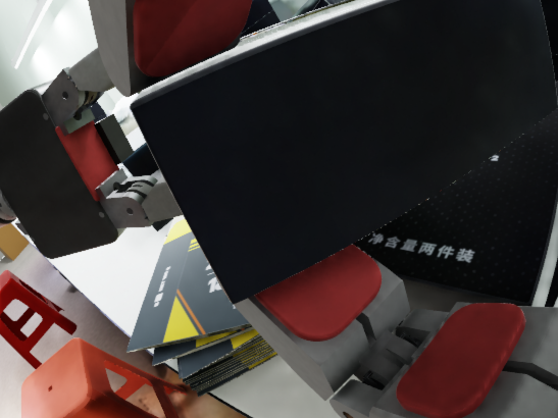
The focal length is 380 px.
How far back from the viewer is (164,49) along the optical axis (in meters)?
0.074

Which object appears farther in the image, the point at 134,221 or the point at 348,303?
the point at 134,221

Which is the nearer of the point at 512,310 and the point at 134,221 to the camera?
the point at 512,310

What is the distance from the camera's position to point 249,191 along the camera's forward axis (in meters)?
0.081

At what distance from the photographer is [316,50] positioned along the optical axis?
75mm

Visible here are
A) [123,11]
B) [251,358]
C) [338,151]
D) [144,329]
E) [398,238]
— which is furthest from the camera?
[144,329]

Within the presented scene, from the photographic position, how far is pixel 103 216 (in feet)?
0.913

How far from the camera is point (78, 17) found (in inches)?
61.21

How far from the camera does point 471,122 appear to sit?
0.095 meters

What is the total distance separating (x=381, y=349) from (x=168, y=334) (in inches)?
11.14

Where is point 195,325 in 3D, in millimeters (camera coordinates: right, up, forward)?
(-74, -108, 329)

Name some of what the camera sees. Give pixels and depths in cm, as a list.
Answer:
- black product box (413, 71): 8.3 cm
- red plastic stool (59, 411): 74.6 cm

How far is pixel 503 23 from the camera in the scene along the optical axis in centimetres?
8.8

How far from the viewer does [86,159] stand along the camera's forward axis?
266 millimetres

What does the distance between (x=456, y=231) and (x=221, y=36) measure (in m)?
0.145

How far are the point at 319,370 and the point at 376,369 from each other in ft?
0.053

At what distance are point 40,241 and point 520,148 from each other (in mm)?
391

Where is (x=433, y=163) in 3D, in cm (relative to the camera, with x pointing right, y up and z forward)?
(4.1, 1.1, 9.5)
